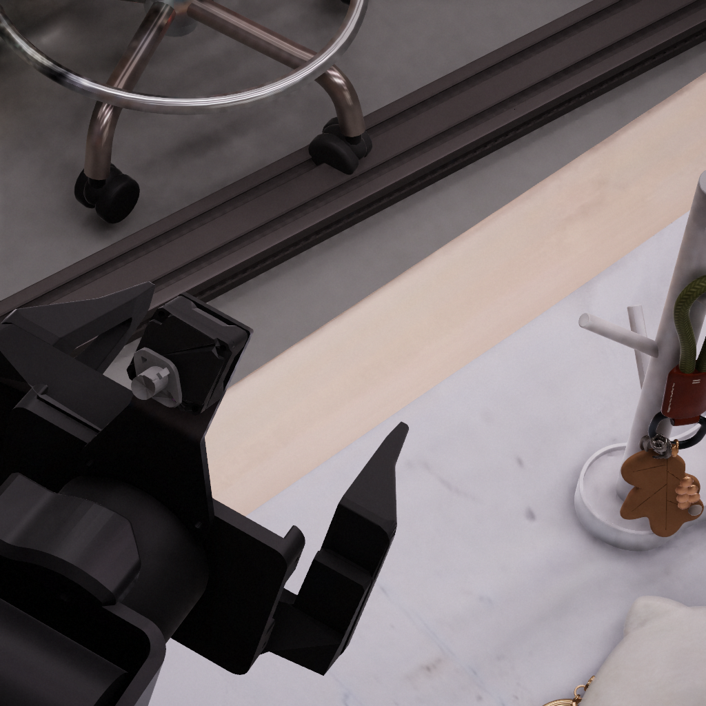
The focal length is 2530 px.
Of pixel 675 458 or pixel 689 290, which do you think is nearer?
pixel 689 290

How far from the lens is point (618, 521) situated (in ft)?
4.278

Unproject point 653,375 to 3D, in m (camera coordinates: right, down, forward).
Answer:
(0.146, 0.011, 1.228)

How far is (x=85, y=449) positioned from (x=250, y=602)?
72mm

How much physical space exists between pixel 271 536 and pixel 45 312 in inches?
4.43

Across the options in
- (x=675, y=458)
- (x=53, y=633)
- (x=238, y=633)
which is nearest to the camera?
(x=53, y=633)

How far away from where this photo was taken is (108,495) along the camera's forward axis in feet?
2.596

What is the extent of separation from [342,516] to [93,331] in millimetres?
111

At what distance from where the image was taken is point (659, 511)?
1.281 meters

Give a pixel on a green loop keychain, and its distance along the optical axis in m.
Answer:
(654,472), 1.261 m

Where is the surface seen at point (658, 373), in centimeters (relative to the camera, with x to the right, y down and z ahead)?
(14.8, 1.0, 122.4)

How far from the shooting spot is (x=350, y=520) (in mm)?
806

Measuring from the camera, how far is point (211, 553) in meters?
0.801

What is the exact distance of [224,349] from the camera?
0.742 meters

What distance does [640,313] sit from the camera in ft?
4.153

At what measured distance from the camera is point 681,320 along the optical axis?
46.11 inches

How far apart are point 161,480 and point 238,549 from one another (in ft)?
0.109

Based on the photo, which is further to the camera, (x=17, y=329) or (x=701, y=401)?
(x=701, y=401)
